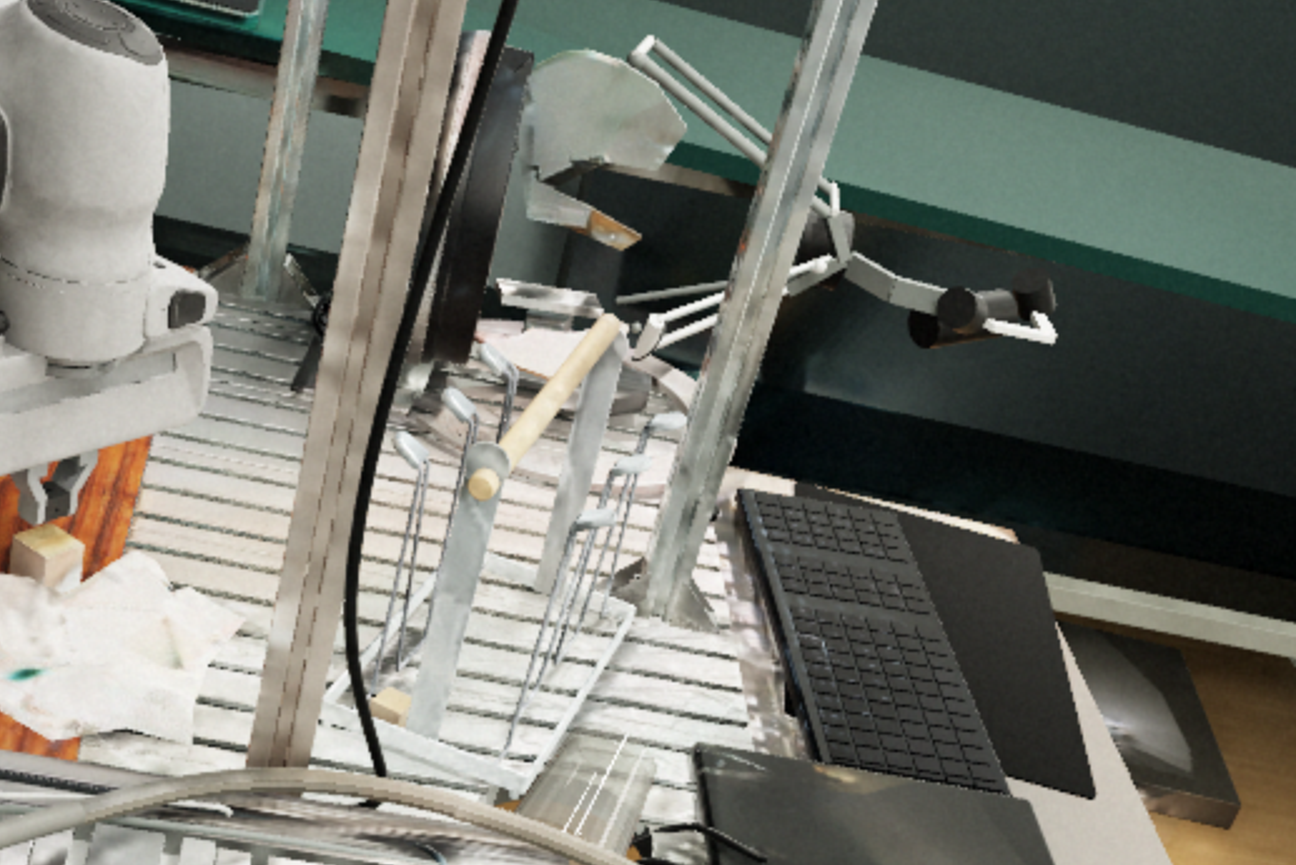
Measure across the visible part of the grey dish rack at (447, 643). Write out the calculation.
Physical size ≈ 23.1 cm
Edges: (448, 767), (554, 373)
Apparent size = √((554 - 448)² + (767 - 373)²) = 408 px
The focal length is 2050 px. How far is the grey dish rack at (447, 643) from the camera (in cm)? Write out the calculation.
Distance from the camera = focal length · physical size / apparent size = 2050 · 23.1 / 408 = 116.1 cm
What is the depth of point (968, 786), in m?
1.286
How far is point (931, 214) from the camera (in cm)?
231.2
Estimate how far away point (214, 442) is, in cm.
143.6
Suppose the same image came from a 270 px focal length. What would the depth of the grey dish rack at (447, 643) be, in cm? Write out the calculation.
Distance from the camera = focal length · physical size / apparent size = 270 · 23.1 / 408 = 15.3 cm
